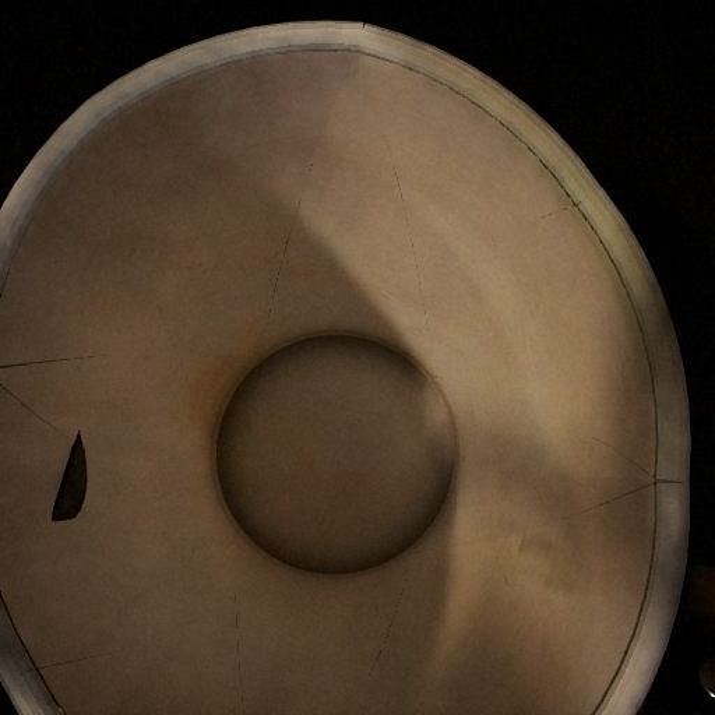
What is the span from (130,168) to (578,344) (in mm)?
63

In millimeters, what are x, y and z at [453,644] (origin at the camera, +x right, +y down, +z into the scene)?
(15, 46, 123)

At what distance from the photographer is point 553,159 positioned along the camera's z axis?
8.8 cm

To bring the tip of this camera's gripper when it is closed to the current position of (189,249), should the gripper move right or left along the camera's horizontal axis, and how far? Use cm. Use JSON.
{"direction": "left", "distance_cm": 2.3}

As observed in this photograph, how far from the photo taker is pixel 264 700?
114 mm

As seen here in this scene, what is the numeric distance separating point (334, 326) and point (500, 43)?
0.307 feet

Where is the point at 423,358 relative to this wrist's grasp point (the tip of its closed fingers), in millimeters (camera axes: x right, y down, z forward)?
(20, -8, 56)

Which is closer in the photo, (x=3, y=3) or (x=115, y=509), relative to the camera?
(x=115, y=509)

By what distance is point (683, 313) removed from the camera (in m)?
0.20

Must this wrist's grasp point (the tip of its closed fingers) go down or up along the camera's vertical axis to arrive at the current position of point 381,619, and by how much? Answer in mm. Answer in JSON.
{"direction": "down", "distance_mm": 43}

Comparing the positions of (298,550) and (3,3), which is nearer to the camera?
(298,550)

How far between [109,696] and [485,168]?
7.9 cm

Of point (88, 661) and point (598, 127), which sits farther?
point (598, 127)

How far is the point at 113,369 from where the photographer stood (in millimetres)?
121

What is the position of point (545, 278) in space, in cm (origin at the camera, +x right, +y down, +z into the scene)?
(2.6, -1.1, 10.5)

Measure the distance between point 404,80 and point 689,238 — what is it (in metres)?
0.14

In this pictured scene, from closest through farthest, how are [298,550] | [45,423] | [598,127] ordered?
[45,423]
[298,550]
[598,127]

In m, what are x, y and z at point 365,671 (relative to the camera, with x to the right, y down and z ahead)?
(0.001, 0.052, 0.128)

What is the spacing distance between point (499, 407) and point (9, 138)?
0.502 ft

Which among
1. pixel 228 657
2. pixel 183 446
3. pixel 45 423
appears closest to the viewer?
pixel 45 423

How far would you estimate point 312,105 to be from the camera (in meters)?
0.10

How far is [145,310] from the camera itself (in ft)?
0.41

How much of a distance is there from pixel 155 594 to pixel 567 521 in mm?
63

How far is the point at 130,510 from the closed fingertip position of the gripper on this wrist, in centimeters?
3.6

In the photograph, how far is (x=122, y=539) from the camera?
0.386 ft

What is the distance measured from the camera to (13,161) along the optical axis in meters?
0.21

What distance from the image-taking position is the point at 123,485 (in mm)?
124
